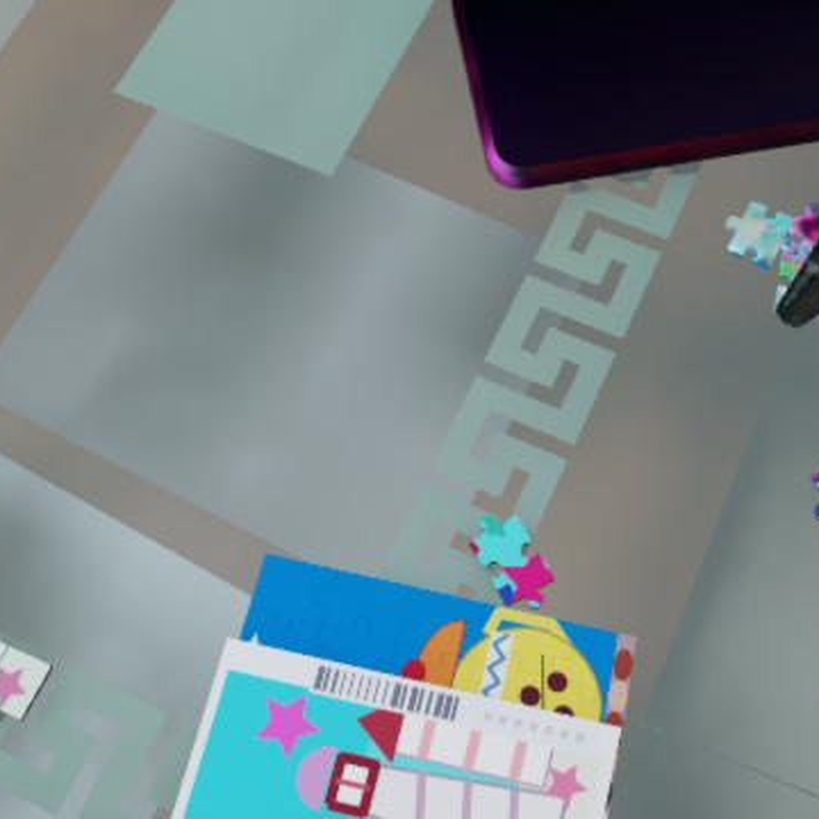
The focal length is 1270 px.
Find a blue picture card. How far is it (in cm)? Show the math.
Location: (349, 629)
Opposite edges: (252, 595), (630, 683)
Size in the image = sqrt((630 - 252)^2 + (683 - 595)^2) = 388 px
Actual size: about 10.2 cm
Distance = focal length * actual size / size in the image = 1270 * 10.2 / 388 = 33.4 cm
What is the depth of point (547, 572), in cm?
34.0
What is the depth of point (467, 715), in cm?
32.3
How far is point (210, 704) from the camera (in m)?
0.326
